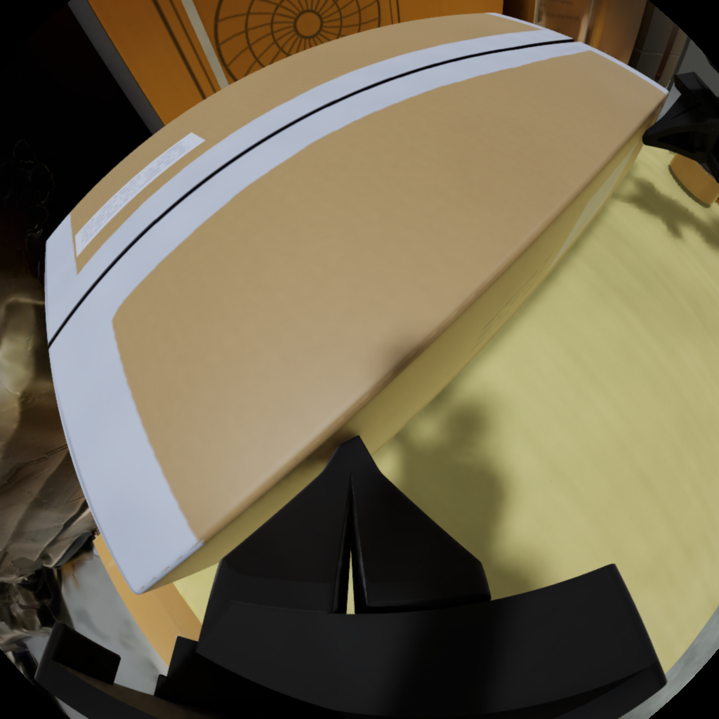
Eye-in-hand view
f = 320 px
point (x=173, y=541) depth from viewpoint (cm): 7.4
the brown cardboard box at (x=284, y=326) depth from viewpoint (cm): 9.0
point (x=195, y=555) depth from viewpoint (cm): 7.8
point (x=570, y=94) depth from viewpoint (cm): 12.3
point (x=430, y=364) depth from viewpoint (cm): 10.8
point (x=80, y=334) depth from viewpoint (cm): 10.6
